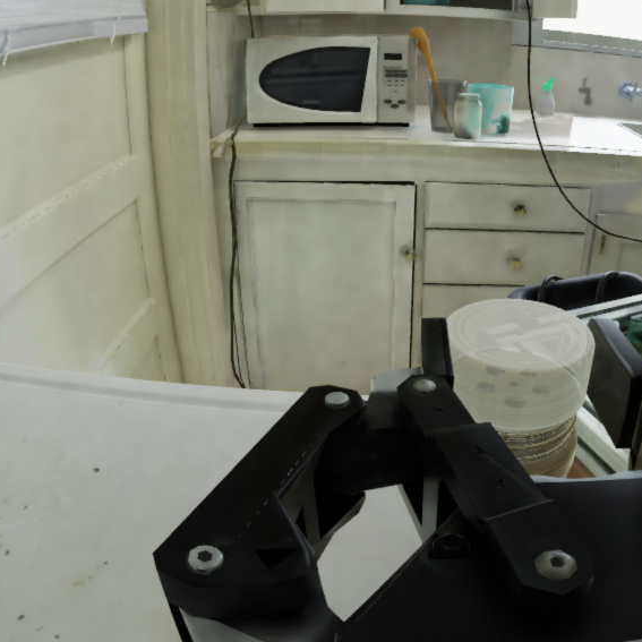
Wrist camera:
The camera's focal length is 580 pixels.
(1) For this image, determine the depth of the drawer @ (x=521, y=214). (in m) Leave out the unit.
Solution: 1.49
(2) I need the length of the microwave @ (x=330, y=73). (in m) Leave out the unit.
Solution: 0.47
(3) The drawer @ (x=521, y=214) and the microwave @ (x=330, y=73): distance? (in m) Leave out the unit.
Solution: 0.64
